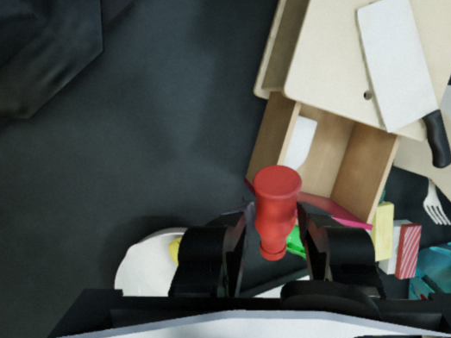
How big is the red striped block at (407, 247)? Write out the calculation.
Actual size ≈ 7.7 cm
Edges: (404, 278), (411, 223)
Apparent size = sqrt((411 - 404)^2 + (278 - 223)^2) = 55 px
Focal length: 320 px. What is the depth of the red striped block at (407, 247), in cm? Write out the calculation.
Depth = focal length * actual size / apparent size = 320 * 7.7 / 55 = 44.8 cm
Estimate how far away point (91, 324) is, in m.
0.108
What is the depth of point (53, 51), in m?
0.263
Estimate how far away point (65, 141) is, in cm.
31.1
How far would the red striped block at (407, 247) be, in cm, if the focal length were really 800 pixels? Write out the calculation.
Depth = focal length * actual size / apparent size = 800 * 7.7 / 55 = 112.0 cm
